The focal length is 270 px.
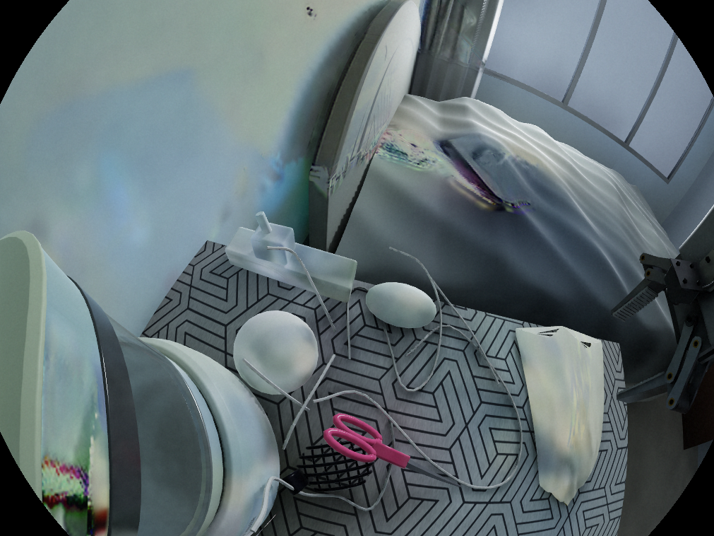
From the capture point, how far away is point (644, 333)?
49.0cm

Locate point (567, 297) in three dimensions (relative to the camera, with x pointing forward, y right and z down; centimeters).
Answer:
(52.4, 51.6, 7.2)

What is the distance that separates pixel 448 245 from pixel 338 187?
0.30 m

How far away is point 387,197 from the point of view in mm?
787

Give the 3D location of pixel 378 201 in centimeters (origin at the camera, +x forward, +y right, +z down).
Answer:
(77.7, 6.2, -19.3)

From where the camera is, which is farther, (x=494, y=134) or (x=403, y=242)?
(x=494, y=134)

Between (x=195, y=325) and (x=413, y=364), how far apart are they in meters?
0.24

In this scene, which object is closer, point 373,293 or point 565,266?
point 373,293

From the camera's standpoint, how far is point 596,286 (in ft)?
1.76

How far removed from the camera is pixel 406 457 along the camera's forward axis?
0.19 meters

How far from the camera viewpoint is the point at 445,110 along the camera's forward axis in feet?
4.23

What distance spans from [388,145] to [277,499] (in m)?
1.05

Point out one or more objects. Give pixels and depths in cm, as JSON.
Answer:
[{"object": "white packaging", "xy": [563, 409], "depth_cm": 22.0}]

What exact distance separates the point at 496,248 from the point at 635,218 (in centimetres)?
123.2

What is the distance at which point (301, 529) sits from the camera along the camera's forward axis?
15.6cm

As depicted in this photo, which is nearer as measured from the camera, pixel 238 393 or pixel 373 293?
pixel 238 393

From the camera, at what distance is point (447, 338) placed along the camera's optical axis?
0.935 ft

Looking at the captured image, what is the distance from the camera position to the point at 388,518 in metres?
0.17
